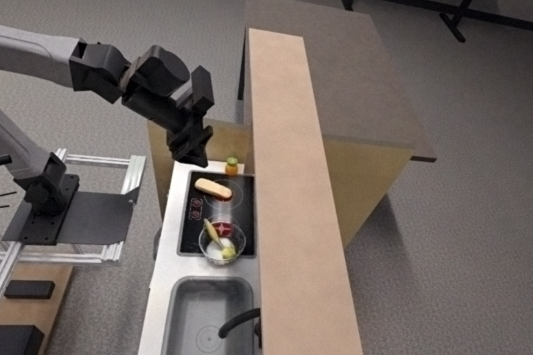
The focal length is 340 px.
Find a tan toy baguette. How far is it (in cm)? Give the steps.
Location: (211, 186)
Endpoints: (196, 182), (231, 195)
Size in pixels = √((231 − 196)² + (195 − 182)²) = 37 px
True size ≈ 10.4 cm
Distance = focal length × true size ÷ size in pixels = 340 × 10.4 ÷ 37 = 95.6 cm
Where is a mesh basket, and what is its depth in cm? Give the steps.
Location: (213, 255)
Endpoints: (206, 257), (237, 226)
Size in pixels = √((237 − 206)² + (257 − 226)²) = 44 px
True size ≈ 10.9 cm
Distance = focal length × true size ÷ size in pixels = 340 × 10.9 ÷ 44 = 84.2 cm
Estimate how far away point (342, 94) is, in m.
1.398
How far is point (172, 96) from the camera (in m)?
2.213
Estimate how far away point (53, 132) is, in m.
1.829
